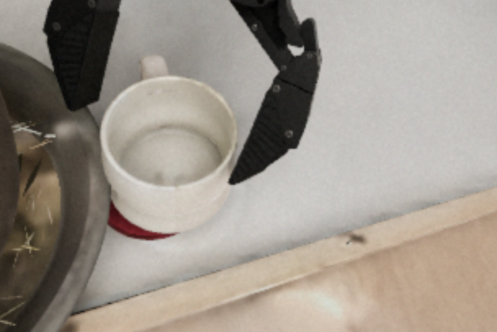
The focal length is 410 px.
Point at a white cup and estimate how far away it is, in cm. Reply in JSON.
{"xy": [174, 146], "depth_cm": 33.1}
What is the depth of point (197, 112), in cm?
31.1
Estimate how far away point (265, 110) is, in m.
0.238
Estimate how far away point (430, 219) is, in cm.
34.4
